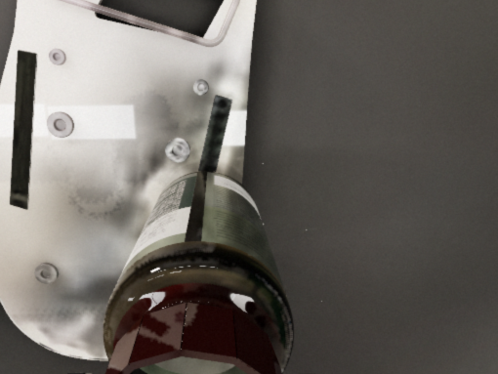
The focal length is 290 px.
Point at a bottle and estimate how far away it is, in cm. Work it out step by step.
Position in the image: (205, 237)
Edges: (103, 323), (293, 341)
Size in pixels = √((293 − 103)² + (341 − 323)²) = 191 px
Real size ≈ 5.9 cm
Distance = focal length × real size ÷ size in pixels = 290 × 5.9 ÷ 191 = 9.0 cm
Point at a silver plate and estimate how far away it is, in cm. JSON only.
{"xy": [43, 179], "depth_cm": 18.0}
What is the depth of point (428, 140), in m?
0.198
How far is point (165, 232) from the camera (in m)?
0.103
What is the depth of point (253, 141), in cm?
19.8
